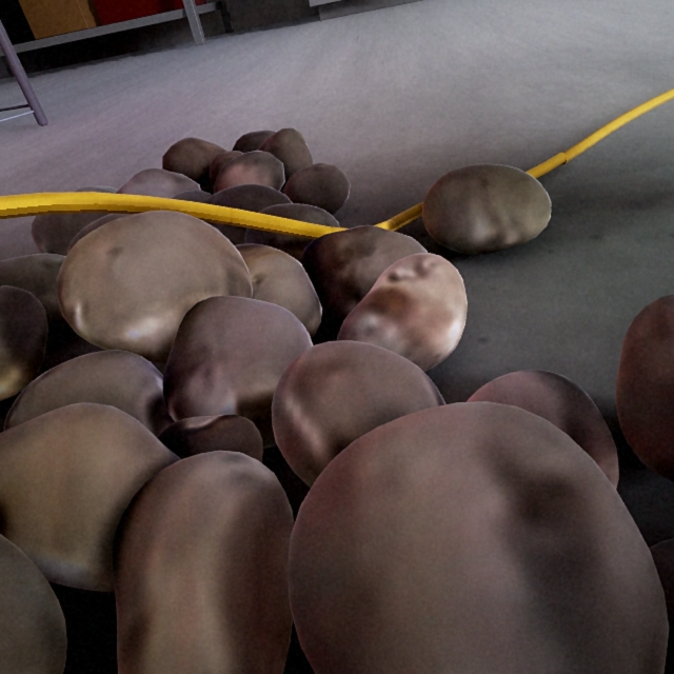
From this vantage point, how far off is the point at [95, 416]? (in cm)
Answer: 9.0 centimetres
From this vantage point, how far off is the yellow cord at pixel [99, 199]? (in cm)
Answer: 14.1 centimetres
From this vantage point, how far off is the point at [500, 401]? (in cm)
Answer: 9.7 centimetres
